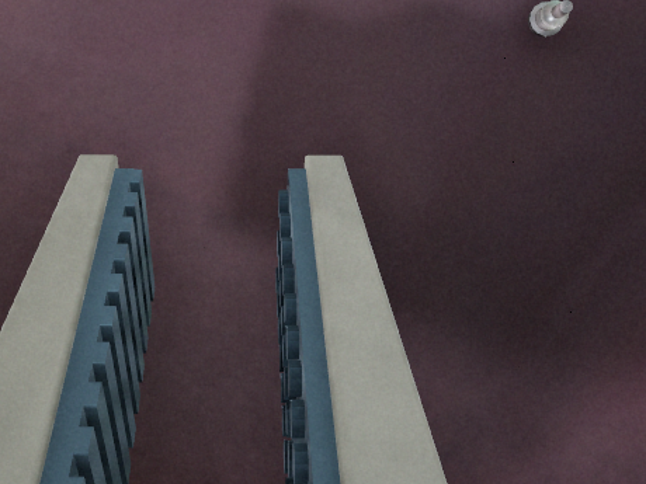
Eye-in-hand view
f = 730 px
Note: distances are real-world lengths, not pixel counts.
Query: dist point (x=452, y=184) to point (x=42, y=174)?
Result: 2.9 inches
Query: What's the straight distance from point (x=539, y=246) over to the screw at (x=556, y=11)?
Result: 1.6 inches
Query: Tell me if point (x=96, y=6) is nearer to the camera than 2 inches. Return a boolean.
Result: False
